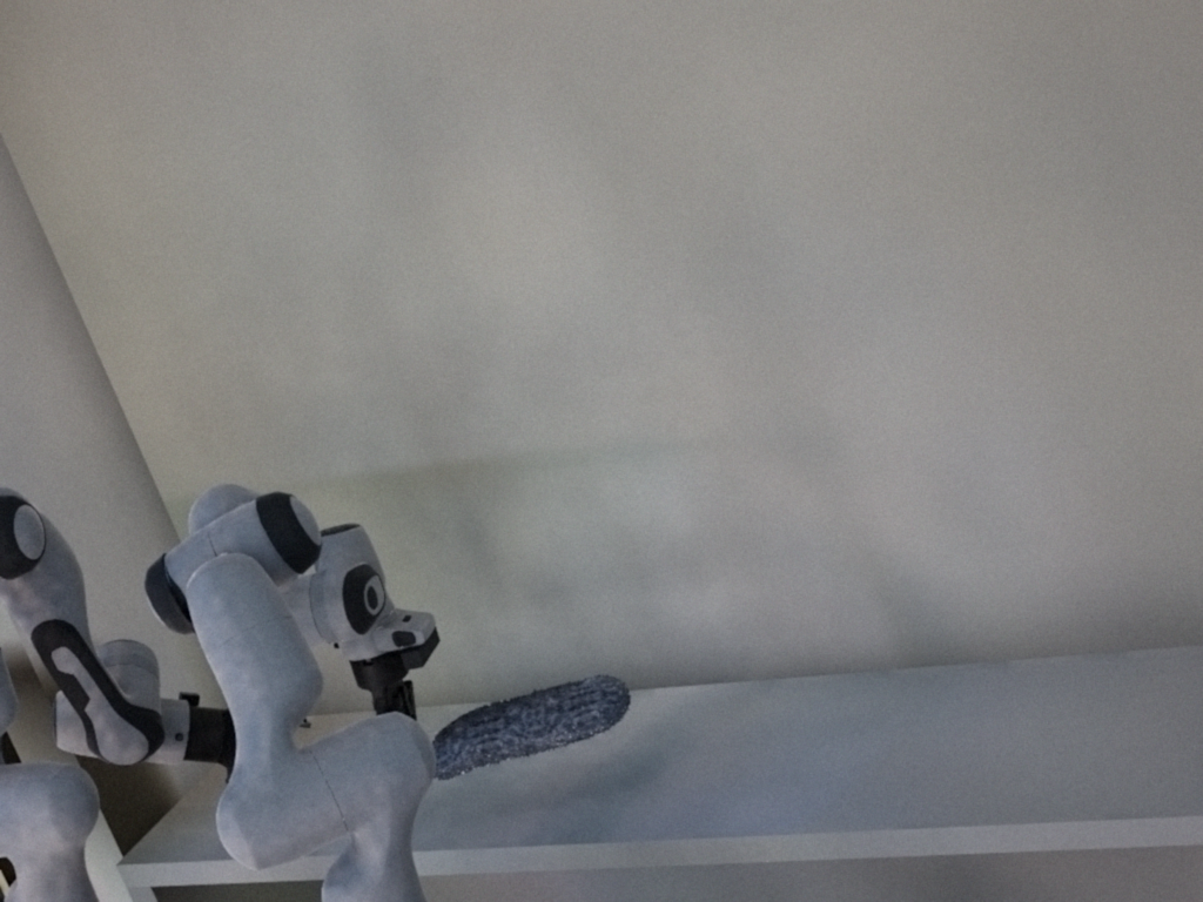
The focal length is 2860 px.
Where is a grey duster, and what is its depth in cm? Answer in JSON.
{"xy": [494, 725], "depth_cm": 381.0}
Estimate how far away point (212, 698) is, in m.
4.39
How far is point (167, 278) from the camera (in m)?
4.13
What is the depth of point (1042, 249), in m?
3.47
